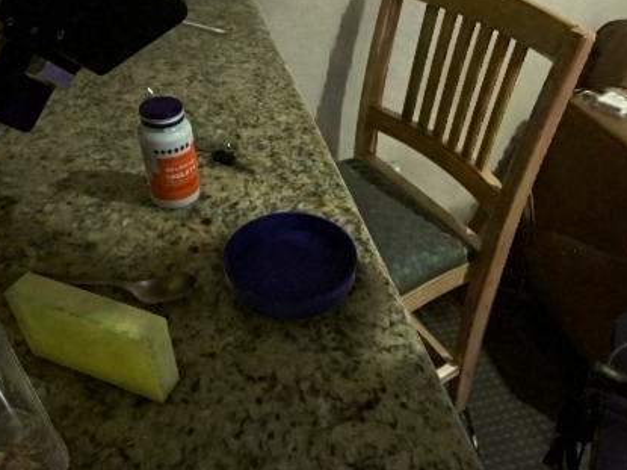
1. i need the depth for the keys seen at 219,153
60.9 cm
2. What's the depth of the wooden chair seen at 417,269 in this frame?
98.0 cm
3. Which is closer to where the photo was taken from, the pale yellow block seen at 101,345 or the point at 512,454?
the pale yellow block seen at 101,345
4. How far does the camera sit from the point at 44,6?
25.0 cm
